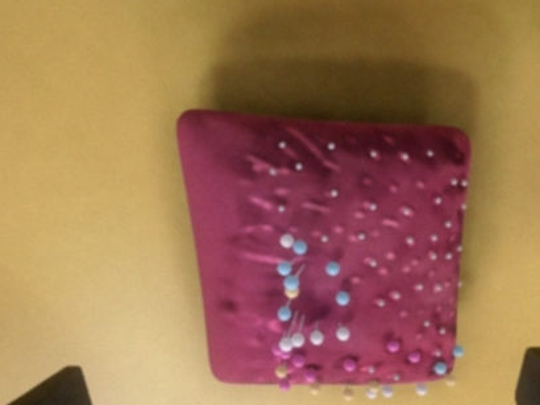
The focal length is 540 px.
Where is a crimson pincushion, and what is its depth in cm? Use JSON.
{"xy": [352, 222], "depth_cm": 14.9}
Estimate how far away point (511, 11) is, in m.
0.164
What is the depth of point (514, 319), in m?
0.194
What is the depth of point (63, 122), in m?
0.182
